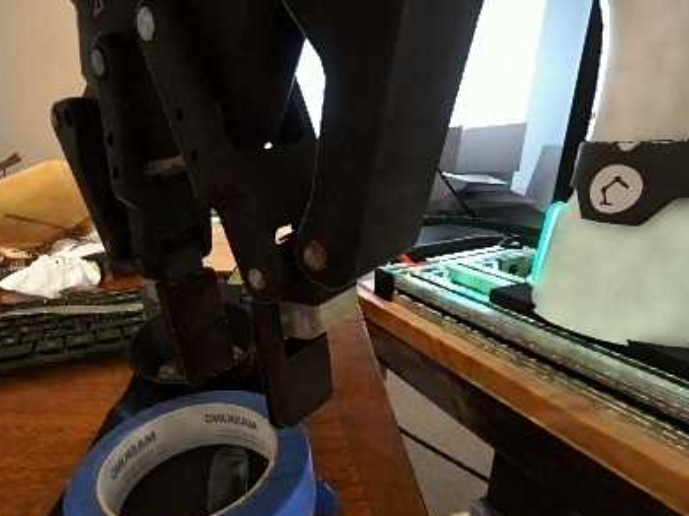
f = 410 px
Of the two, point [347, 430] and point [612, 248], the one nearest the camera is point [347, 430].
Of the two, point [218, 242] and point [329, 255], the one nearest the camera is point [329, 255].
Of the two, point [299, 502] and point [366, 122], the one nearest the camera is point [366, 122].
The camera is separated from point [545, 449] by 15.0 inches.
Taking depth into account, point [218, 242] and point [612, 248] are 20.5 inches apart.
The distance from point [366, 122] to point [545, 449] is 15.6 inches.
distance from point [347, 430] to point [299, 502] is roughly 4.1 inches
